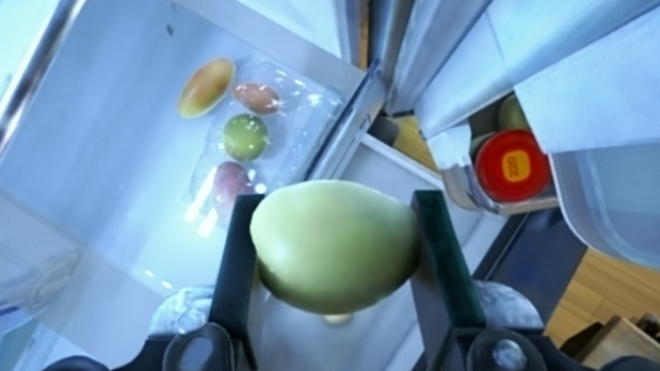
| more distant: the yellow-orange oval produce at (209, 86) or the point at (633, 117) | The yellow-orange oval produce at (209, 86). |
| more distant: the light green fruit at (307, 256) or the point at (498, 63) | The point at (498, 63). |
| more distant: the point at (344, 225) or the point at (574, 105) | The point at (574, 105). |
